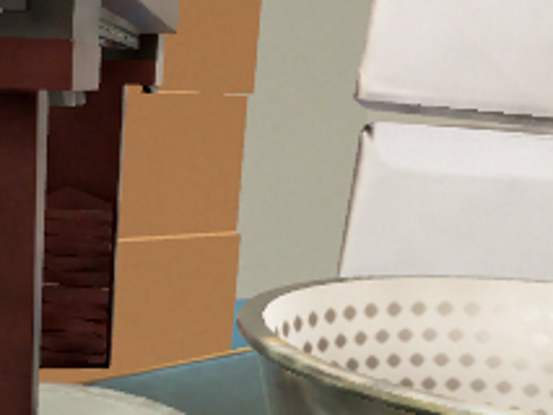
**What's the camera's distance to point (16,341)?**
approximately 13.4 centimetres

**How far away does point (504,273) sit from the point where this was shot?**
approximately 22.2 centimetres

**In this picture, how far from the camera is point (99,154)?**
approximately 23.5 centimetres

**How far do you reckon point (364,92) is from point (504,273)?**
approximately 5.5 centimetres

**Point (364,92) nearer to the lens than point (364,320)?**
no

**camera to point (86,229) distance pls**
approximately 23.4 centimetres

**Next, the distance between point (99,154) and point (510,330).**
approximately 11.8 centimetres

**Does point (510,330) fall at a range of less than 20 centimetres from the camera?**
yes

